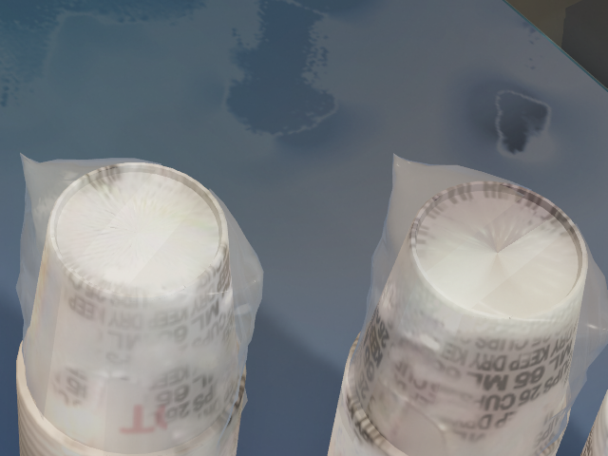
**Which of the spot at pixel (394,436) and the spot at pixel (69,108) is at the greater distance from the camera?**
the spot at pixel (69,108)

**Which one is deeper in the image, the spot at pixel (266,276) or the spot at pixel (60,307)?**
the spot at pixel (266,276)

**Looking at this photo, what's the depth of the spot at pixel (341,157)? Round it. Say it as you would aloud.**
sixty centimetres

**What's the camera's distance to the spot at pixel (281,272)? Round it. Say it as you would aloud.**
fifty-seven centimetres

